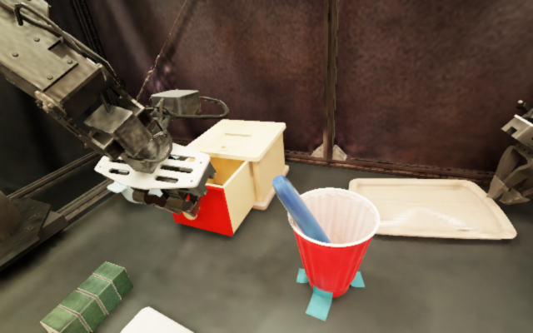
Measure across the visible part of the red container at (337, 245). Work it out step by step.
Actual size ≈ 12.6 cm
Edges: (330, 188), (344, 292)
Size in pixels = √((344 − 330)² + (292 − 188)²) = 105 px
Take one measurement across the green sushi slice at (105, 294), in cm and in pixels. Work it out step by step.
Actual size ≈ 5.1 cm
Edges: (87, 278), (117, 305)
Size in pixels = √((117 − 87)² + (305 − 278)²) = 40 px
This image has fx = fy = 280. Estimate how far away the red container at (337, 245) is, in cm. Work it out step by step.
Depth = focal length × actual size / size in pixels = 280 × 12.6 / 105 = 33.6 cm
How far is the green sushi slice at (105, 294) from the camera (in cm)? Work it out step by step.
Depth = focal length × actual size / size in pixels = 280 × 5.1 / 40 = 35.7 cm
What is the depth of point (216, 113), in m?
0.689
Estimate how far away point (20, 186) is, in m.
0.625
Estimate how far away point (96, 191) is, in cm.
57.4
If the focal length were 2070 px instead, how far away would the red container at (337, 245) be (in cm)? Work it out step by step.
Depth = focal length × actual size / size in pixels = 2070 × 12.6 / 105 = 248.4 cm
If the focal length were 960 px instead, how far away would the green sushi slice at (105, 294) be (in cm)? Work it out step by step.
Depth = focal length × actual size / size in pixels = 960 × 5.1 / 40 = 122.4 cm
